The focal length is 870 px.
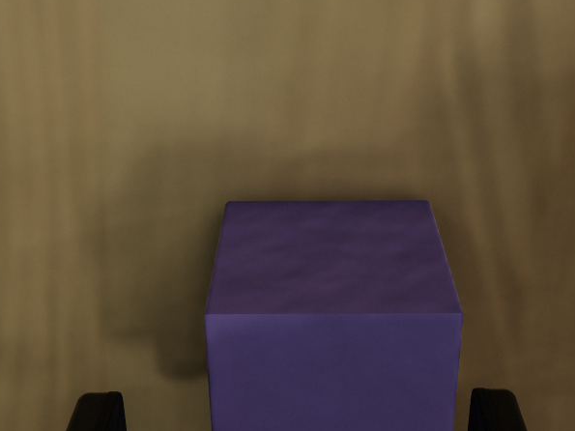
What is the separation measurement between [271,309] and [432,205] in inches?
1.81

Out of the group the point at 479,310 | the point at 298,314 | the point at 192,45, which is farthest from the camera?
the point at 479,310

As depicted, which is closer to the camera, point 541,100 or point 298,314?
point 298,314

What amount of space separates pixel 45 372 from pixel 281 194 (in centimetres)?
6.1

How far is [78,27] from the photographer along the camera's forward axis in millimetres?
143

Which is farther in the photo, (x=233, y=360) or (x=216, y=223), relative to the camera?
(x=216, y=223)

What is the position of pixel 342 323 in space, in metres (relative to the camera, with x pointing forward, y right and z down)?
(0.122, 0.008, 0.015)

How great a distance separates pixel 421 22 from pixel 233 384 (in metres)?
0.07

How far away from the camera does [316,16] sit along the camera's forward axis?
0.14m

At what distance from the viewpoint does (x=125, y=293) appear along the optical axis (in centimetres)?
16.5

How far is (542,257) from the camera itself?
0.16m

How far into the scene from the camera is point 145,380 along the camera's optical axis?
17.4 centimetres

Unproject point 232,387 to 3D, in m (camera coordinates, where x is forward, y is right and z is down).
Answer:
(0.128, -0.008, 0.025)

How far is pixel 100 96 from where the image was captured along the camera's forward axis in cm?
14.8

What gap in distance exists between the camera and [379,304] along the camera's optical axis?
0.405 feet

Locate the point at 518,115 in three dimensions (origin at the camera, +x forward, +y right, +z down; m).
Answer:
(0.148, 0.040, -0.017)

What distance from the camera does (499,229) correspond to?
0.517 feet

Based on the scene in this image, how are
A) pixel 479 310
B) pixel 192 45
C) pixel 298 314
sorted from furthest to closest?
pixel 479 310 > pixel 192 45 > pixel 298 314

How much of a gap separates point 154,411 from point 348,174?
0.07 meters

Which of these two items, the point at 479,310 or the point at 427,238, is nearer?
the point at 427,238

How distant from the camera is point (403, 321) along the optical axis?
0.12m

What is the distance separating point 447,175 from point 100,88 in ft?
0.20

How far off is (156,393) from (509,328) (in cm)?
7.2
